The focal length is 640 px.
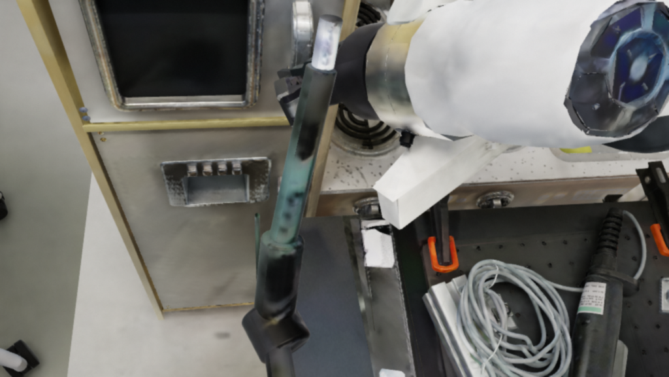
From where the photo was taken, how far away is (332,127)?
0.737m

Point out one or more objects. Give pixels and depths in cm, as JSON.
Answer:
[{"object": "coiled gray cable", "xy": [509, 273], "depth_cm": 64.2}]

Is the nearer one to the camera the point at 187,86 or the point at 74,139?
the point at 187,86

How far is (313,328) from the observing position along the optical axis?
64.5cm

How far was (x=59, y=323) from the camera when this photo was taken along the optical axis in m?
1.306

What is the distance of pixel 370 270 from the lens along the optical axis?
0.678 metres

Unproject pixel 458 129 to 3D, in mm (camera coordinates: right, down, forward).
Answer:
(77, -37, 398)

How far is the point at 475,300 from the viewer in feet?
1.915

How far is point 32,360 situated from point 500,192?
92.0 centimetres

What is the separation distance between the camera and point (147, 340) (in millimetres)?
1311

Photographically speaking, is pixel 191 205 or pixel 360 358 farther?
pixel 191 205

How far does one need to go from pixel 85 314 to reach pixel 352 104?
104.1 cm

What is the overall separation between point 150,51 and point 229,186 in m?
0.331

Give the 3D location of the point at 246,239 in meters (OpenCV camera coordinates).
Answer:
(-0.139, 0.080, 1.017)

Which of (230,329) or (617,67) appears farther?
(230,329)

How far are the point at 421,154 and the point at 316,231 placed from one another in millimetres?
248

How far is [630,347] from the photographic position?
0.665m

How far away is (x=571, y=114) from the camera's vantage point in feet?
1.024
